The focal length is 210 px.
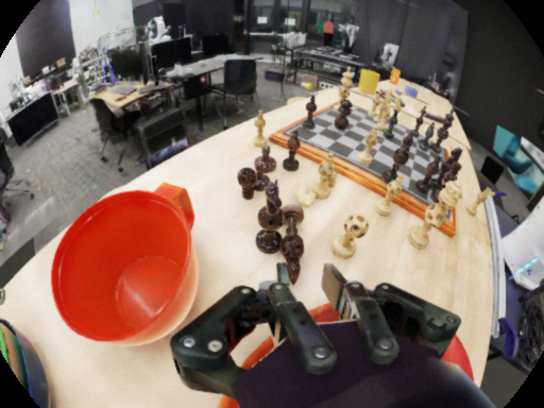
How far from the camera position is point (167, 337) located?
0.510 feet

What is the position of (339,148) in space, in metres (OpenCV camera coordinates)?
(0.123, -0.102, 0.366)

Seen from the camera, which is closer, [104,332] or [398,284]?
[104,332]

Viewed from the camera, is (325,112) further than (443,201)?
Yes

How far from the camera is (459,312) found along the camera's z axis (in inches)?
6.74

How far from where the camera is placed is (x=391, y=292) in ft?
0.336

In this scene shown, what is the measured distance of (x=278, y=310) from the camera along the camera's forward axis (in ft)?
0.293

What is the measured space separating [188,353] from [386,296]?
0.106 metres

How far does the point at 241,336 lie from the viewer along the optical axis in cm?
9.7

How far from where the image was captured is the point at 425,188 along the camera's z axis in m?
0.290

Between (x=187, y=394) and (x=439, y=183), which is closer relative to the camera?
(x=187, y=394)

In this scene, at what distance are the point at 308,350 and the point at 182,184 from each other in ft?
0.965

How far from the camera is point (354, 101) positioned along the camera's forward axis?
0.669 metres

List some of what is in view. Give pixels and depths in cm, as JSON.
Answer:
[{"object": "red container", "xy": [148, 281], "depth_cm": 19.2}]

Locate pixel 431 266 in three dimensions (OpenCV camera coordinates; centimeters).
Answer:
(21.6, 8.4, 22.3)

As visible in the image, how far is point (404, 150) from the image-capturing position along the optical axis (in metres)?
0.263

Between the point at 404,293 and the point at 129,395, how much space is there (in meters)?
0.241

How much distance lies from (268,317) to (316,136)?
353 millimetres
